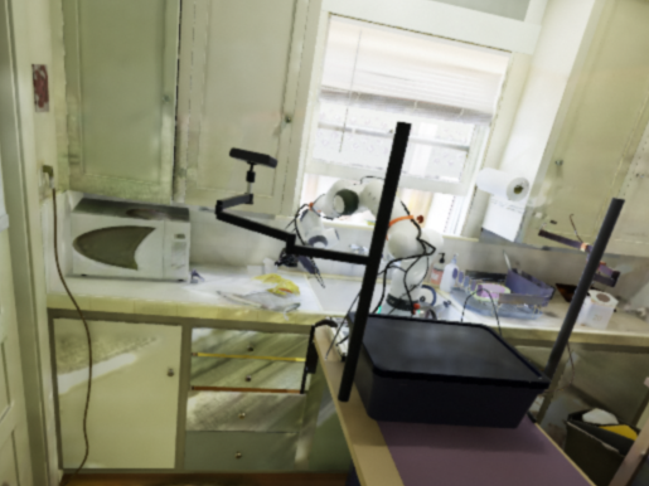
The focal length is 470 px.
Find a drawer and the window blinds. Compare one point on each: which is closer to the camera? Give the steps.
Drawer: pixel (213, 345), depth ~ 192.5 cm
Window blinds: pixel (427, 84), depth ~ 219.1 cm
Comparison: 192.5 < 219.1
Answer: drawer
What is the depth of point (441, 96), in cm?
222.2
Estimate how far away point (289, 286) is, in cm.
211.3
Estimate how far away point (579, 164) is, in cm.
215.3
